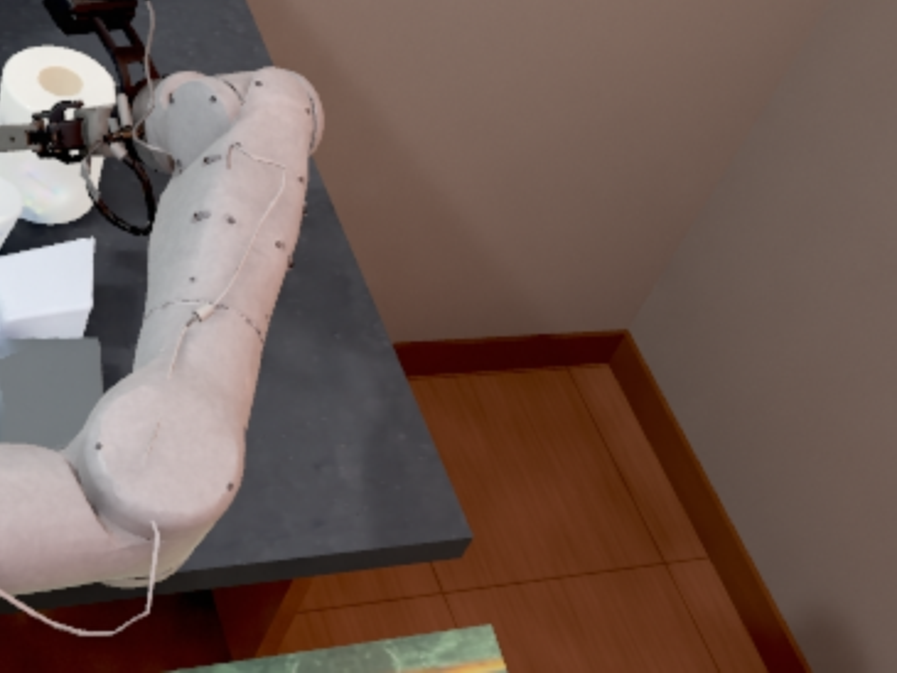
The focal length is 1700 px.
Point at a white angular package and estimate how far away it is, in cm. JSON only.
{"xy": [25, 281], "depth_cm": 143.7}
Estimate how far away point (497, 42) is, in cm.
241.1
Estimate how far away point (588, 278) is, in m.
2.926
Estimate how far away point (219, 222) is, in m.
1.137
